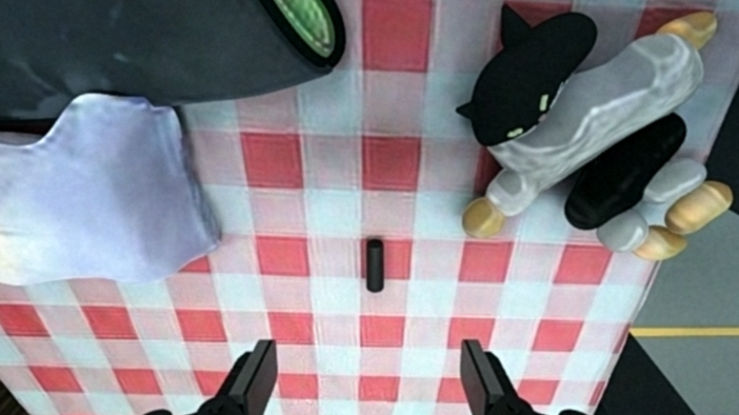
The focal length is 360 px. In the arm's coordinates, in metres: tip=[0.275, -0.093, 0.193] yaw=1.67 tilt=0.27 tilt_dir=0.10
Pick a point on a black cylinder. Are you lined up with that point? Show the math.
Black cylinder: at (377, 244)
Going straight down, the gripper lands at: (371, 223)
Gap right in the image ≈ 0.005 m
Gap up in the image ≈ -0.014 m
Image right, in the arm's axes = (cos(yaw), sin(yaw)) = (cos(1.67), sin(1.67)) = (-0.099, 0.995)
Image up, in the arm's axes = (-sin(yaw), cos(yaw)) = (-0.995, -0.099)
Move = gap right × image right + gap up × image up = 0.005 × (-0.099, 0.995) + (-0.014) × (-0.995, -0.099) = (0.013, 0.006) m
New position = tip + move = (0.275, -0.093) + (0.013, 0.006) = (0.288, -0.087) m
Distance to move = √(0.013² + 0.006²) = 0.014 m
Lined up (within 0.02 m)? 0.014 < 0.02, so yes
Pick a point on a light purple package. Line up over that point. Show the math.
Light purple package: at (100, 175)
Going straight down, the gripper lands at: (371, 223)
Gap right in the image ≈ -0.153 m
Gap up in the image ≈ 0.061 m
Image right, in the arm's axes = (cos(yaw), sin(yaw)) = (cos(1.67), sin(1.67)) = (-0.099, 0.995)
Image up, in the arm's axes = (-sin(yaw), cos(yaw)) = (-0.995, -0.099)
Move = gap right × image right + gap up × image up = -0.153 × (-0.099, 0.995) + 0.061 × (-0.995, -0.099) = (-0.046, -0.158) m
New position = tip + move = (0.275, -0.093) + (-0.046, -0.158) = (0.229, -0.251) m
Distance to move = √((-0.046)² + (-0.158)²) = 0.165 m
Lined up already (within 0.02 m)? 0.165 ≥ 0.02, so no
